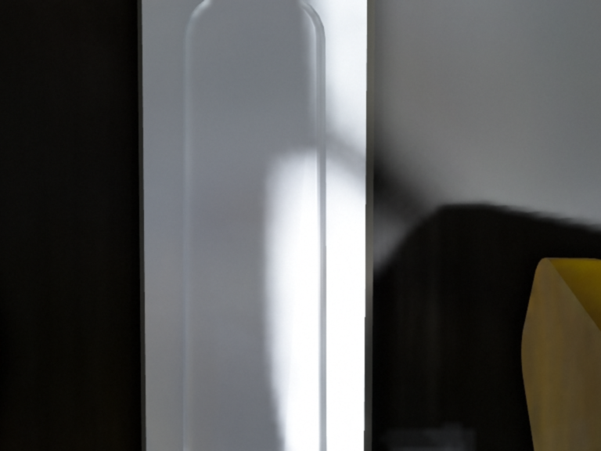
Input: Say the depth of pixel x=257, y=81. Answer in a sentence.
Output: Pixel x=257, y=81 sits 9.7 cm from the camera.
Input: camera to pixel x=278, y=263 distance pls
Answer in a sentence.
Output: The distance between the lens and pixel x=278, y=263 is 9.7 cm.
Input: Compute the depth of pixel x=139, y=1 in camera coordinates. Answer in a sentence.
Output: The z-distance from the camera to pixel x=139, y=1 is 10.1 cm.
